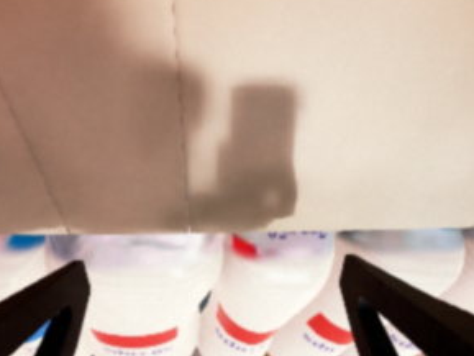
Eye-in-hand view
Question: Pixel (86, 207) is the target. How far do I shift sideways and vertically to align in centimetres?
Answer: It needs 5.3 cm to the left and 1.0 cm up.

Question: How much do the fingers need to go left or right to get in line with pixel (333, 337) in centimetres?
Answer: I'd say 10.5 cm to the right.

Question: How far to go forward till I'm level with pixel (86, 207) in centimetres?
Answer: Looks like 2.9 cm.

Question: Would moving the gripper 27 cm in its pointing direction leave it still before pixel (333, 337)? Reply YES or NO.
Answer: NO

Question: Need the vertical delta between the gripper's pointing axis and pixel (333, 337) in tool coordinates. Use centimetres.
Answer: Move 18.0 cm down.

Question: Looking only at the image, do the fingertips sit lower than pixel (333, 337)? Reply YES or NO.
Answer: NO.

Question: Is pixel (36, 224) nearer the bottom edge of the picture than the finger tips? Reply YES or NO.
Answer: NO.

